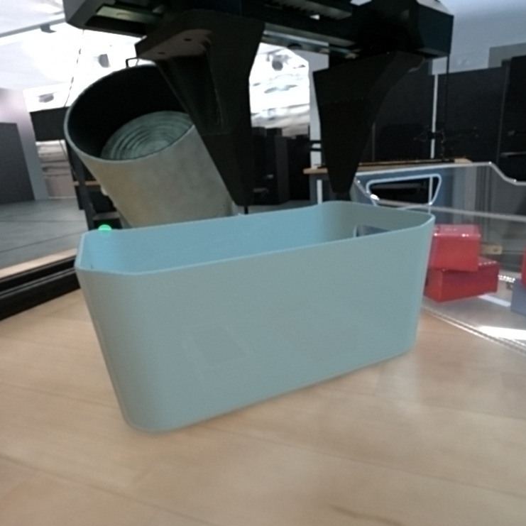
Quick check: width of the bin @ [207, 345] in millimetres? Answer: About 175 mm
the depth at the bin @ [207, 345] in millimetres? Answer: About 181 mm
